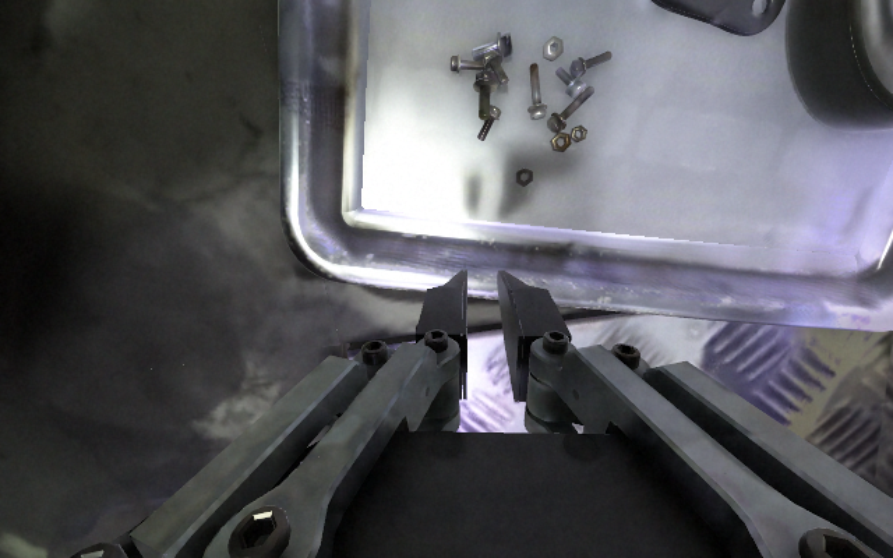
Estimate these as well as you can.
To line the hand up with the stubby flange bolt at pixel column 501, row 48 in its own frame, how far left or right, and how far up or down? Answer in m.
0.006 m to the right / 0.088 m up
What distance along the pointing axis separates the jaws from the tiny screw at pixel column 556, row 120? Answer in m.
About 0.042 m
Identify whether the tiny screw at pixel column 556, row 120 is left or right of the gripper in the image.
Right
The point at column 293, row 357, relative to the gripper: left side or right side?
Left
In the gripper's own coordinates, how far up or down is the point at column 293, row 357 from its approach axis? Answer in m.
0.068 m down
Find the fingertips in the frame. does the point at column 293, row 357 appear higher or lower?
Lower
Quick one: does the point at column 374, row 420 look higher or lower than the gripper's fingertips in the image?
Lower
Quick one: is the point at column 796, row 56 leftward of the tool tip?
No
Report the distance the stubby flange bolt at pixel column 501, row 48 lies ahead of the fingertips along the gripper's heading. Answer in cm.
About 4.5 cm
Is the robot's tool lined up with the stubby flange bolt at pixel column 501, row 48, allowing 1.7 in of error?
No
